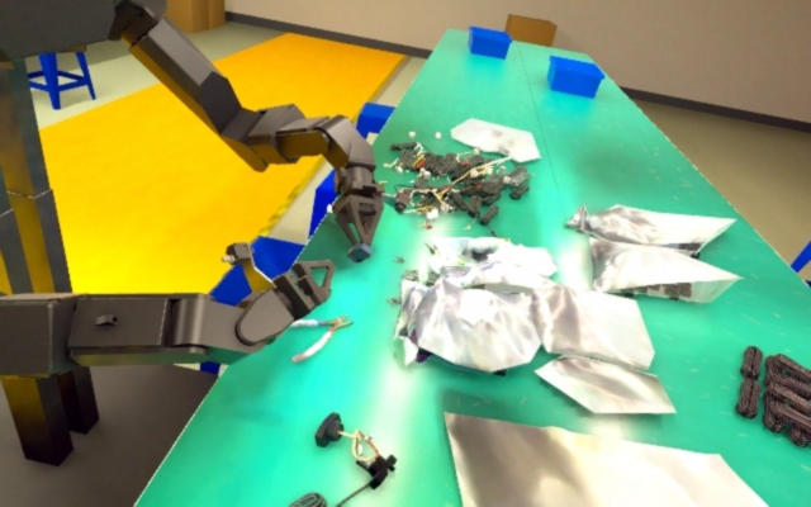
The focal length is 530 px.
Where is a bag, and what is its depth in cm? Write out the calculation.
Location: (574, 377)
Endpoints: (534, 370), (672, 406)
Apparent size = √((672 − 534)² + (406 − 370)²) = 143 px
True size ≈ 23.4 cm
Distance from the camera = focal length × true size / apparent size = 530 × 23.4 / 143 = 86.7 cm
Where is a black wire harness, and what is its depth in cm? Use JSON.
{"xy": [357, 446], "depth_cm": 73.8}
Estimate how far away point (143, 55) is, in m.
0.973
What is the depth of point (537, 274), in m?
1.182
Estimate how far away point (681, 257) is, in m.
1.282
